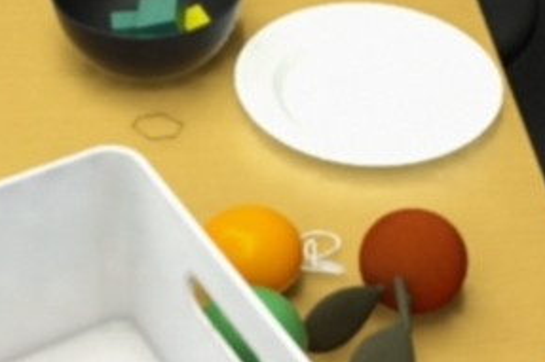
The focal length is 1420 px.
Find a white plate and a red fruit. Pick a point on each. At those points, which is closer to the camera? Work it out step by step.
White plate: at (395, 80), depth ~ 123.2 cm
Red fruit: at (428, 249), depth ~ 98.1 cm
Depths: 98.1 < 123.2
Closer: red fruit
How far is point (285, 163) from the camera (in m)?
1.154
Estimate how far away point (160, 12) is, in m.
1.250
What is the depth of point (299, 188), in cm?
113.2
